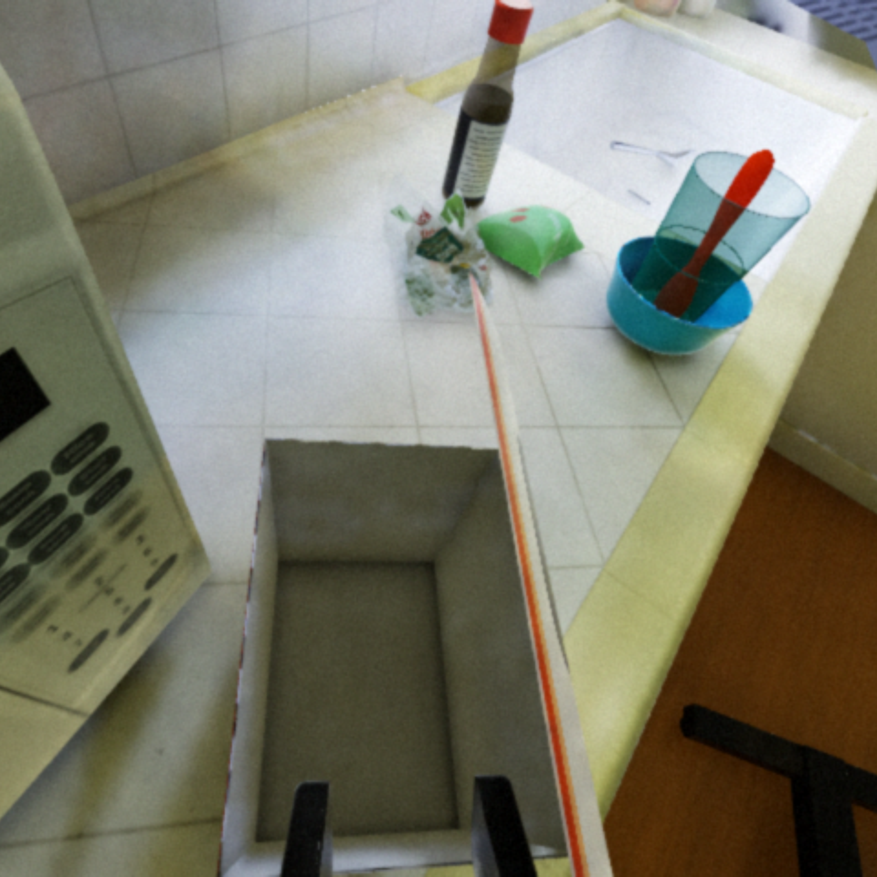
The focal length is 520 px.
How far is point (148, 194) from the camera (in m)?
0.481
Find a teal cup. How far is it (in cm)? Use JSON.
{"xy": [711, 256], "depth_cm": 39.2}
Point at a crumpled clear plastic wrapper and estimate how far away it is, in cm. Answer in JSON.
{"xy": [437, 262], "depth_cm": 45.1}
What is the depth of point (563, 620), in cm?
31.0
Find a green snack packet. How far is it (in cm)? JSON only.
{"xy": [530, 242], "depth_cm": 49.4}
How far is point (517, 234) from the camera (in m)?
0.498
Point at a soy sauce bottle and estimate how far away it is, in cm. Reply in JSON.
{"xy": [488, 112], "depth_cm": 46.2}
